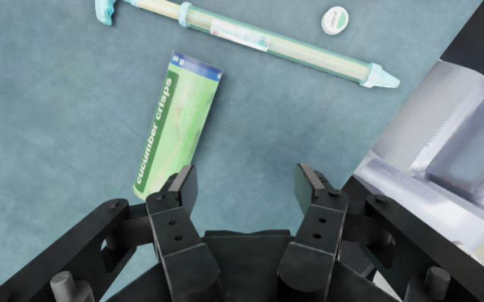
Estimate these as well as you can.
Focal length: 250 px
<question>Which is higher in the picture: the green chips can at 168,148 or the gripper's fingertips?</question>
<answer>the green chips can at 168,148</answer>
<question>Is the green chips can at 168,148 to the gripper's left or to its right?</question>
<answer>left</answer>
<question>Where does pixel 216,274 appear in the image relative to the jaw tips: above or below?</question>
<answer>below</answer>
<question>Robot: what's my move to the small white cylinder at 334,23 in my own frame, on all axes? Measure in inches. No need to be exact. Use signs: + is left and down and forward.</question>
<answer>-5, -5, +8</answer>
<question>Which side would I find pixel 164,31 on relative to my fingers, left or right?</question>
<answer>left</answer>
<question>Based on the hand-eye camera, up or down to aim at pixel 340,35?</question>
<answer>up</answer>
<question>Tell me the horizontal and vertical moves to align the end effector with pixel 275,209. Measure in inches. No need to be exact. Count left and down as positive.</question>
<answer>-2, +6</answer>
